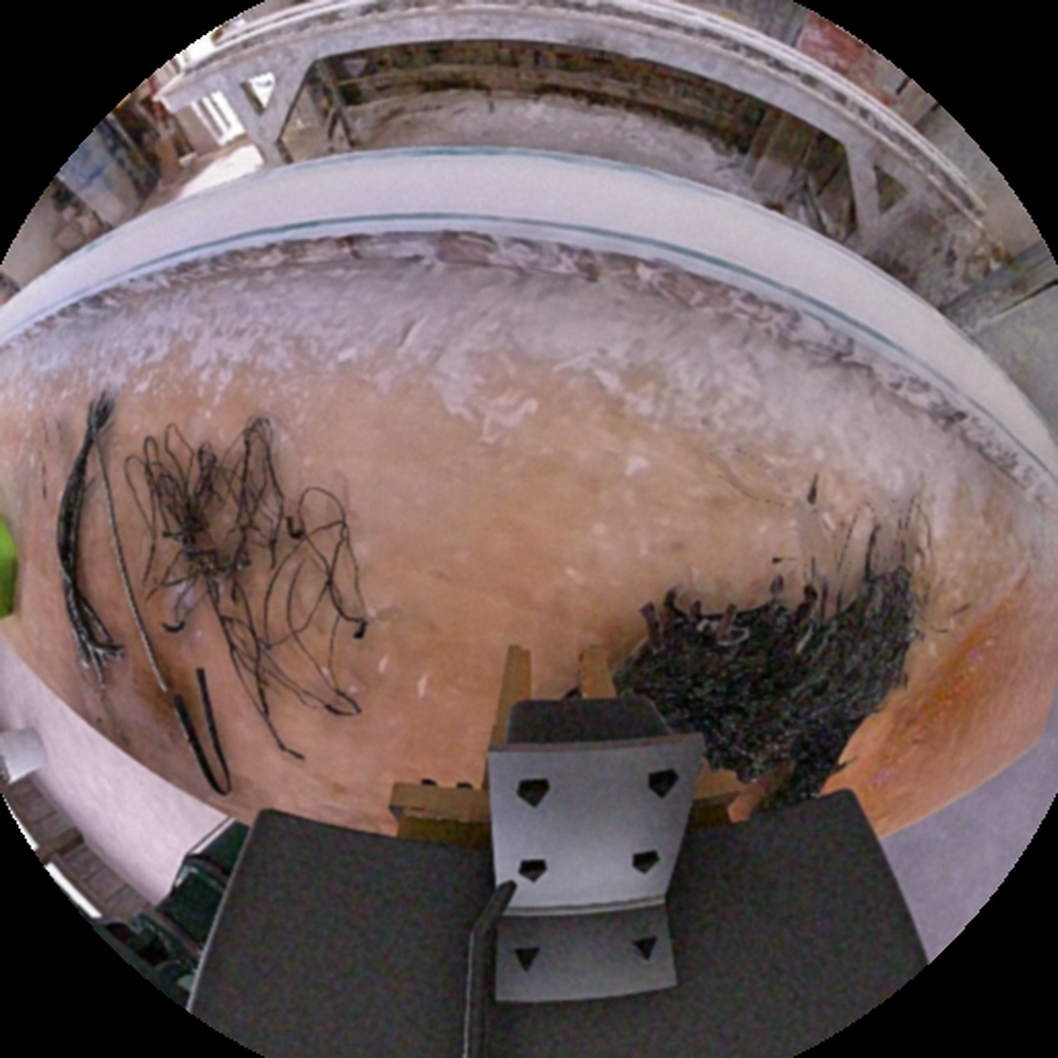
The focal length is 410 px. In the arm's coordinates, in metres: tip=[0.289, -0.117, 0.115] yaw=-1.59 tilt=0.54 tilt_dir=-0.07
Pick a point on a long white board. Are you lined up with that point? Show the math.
Long white board: at (835, 279)
Going straight down, the gripper lands at: (537, 613)
Error right in the image ≈ 0.238 m
Error up in the image ≈ 0.249 m
Image right, in the arm's axes = (cos(yaw), sin(yaw)) = (cos(-1.59), sin(-1.59)) = (-0.019, -1.000)
Image up, in the arm's axes = (-sin(yaw), cos(yaw)) = (1.000, -0.019)
Move = error right × image right + error up × image up = 0.238 × (-0.019, -1.000) + 0.249 × (1.000, -0.019) = (0.244, -0.243) m
Target = tip + move = (0.289, -0.117) + (0.244, -0.243) = (0.533, -0.360) m
Distance to move = √(0.244² + (-0.243)²) = 0.344 m
Lined up (within 0.02 m)? 0.344 ≥ 0.02, so no
